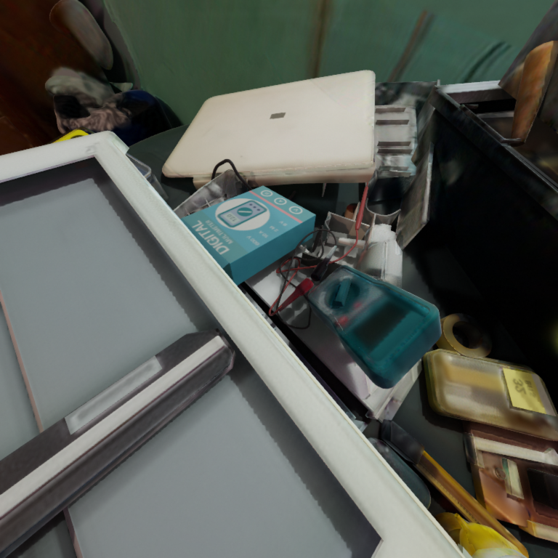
1. Relative to the camera, is the cream rounded rectangular slab near (x=293, y=150) farther off than the yellow case near (x=482, y=379)? Format: JSON
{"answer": true}
2. Relative to the camera, is the teal multimeter near (x=408, y=326) farther off than the orange tool handle near (x=533, y=92)? Format: JSON
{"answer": false}
3. Relative to the camera, is the spot at pixel (x=347, y=439) farther off than the spot at pixel (x=302, y=278)? Format: JSON
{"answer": false}
4. Relative to the camera, is the spot at pixel (x=469, y=127) farther off than the yellow utility knife near (x=430, y=466)? Format: JSON
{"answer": true}
5. Relative to the camera, is the spot at pixel (x=252, y=145) farther off than the spot at pixel (x=377, y=234)? Format: JSON
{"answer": true}
